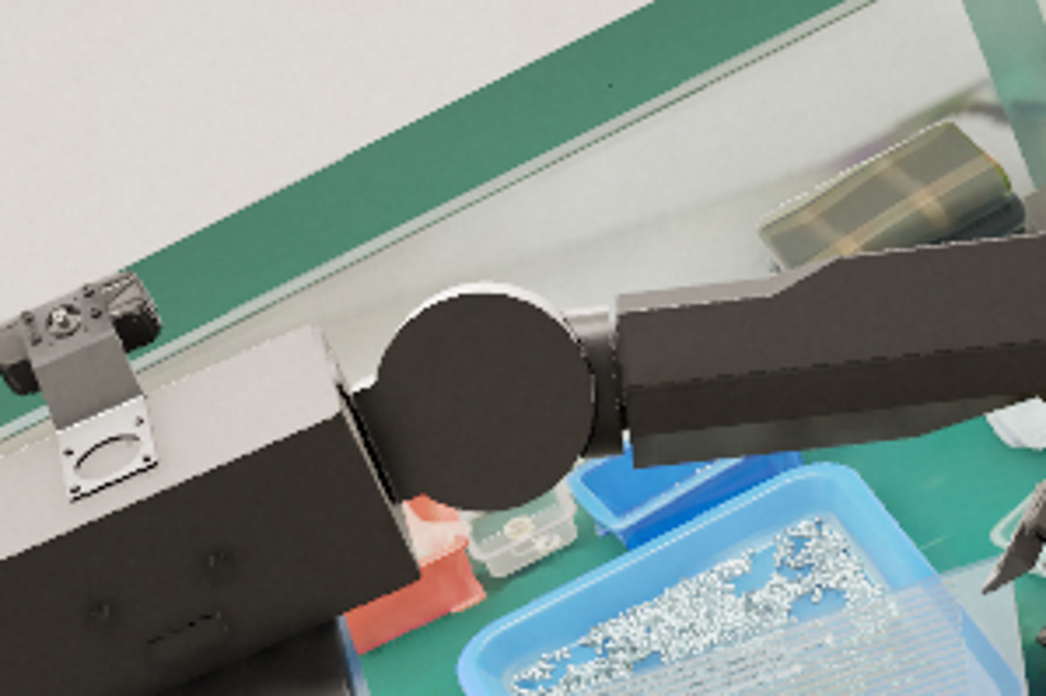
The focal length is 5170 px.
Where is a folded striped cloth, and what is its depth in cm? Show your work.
Position in the image: (848, 208)
Opposite edges: (777, 262), (989, 155)
Size in the image = √((989 - 777)² + (262 - 155)²) = 237 px
Real size ≈ 16.2 cm
Depth = focal length × real size / size in the image = 5170 × 16.2 / 237 = 353.4 cm
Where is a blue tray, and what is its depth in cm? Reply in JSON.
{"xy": [764, 519], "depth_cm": 348.8}
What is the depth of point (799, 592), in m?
3.418
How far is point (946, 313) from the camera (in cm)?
279.1
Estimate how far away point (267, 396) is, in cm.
280.4
